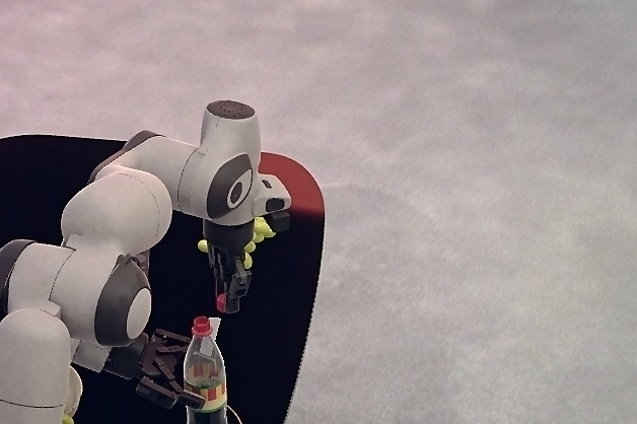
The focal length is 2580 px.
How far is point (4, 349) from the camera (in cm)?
322.1
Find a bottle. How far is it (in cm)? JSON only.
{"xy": [207, 366], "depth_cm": 387.3}
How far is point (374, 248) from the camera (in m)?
5.037
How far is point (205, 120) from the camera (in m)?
3.653
